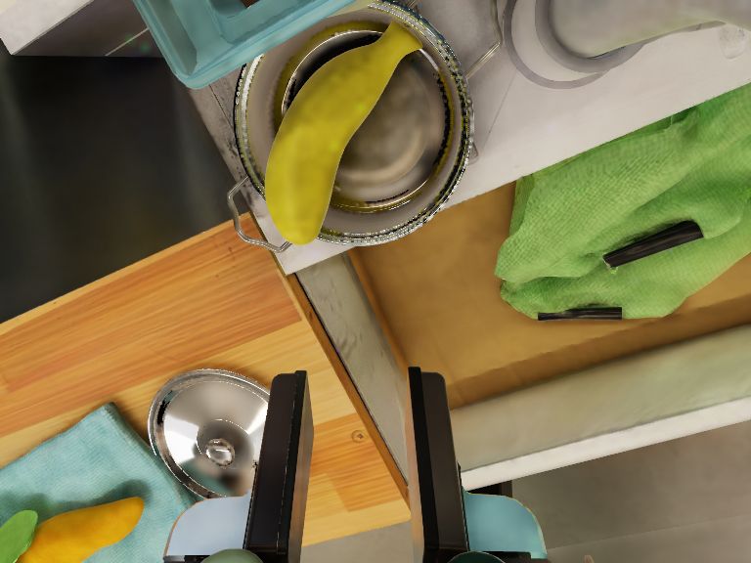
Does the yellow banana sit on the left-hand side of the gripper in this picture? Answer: Yes.
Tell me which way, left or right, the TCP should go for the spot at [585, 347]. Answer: Right.
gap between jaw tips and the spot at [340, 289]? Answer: 233 mm.
